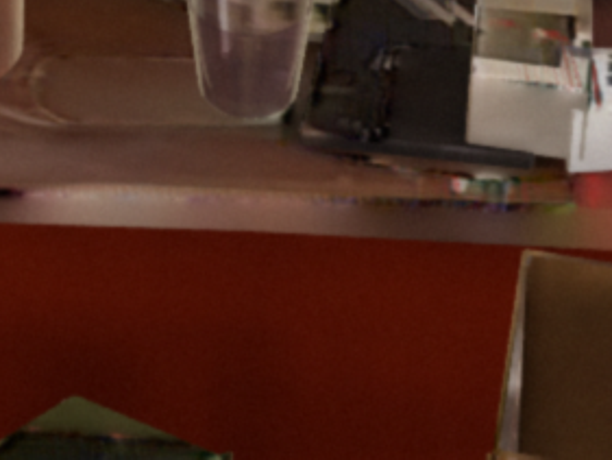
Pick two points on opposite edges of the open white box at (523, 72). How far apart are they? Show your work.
Physical span ≈ 6.8 cm
Opposite edges: (470, 68), (592, 78)
Apparent span = √((592 − 470)² + (78 − 68)²) = 122 px
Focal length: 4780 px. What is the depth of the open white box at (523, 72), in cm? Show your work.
Distance from the camera = focal length × physical span ÷ apparent span = 4780 × 6.8 ÷ 122 = 266.4 cm
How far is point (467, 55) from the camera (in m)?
2.77
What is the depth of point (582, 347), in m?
2.64
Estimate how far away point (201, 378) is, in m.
2.88
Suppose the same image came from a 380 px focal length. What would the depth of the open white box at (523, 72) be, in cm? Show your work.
Distance from the camera = focal length × physical span ÷ apparent span = 380 × 6.8 ÷ 122 = 21.2 cm
